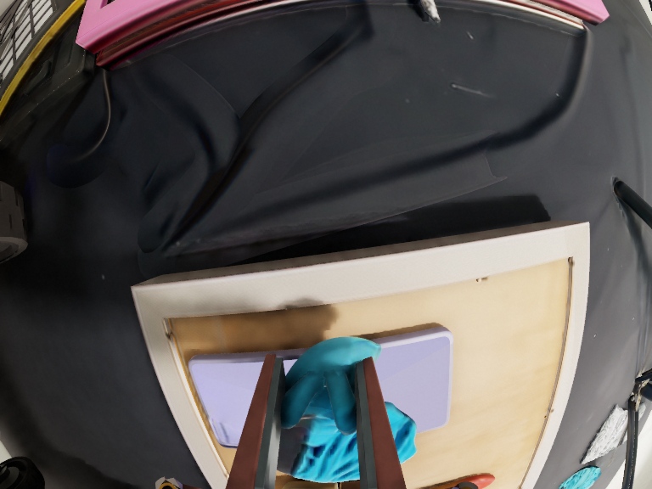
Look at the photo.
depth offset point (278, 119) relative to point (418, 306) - 2 cm
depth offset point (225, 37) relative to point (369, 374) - 6 cm
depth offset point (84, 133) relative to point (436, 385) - 3 cm
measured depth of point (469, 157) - 17 cm
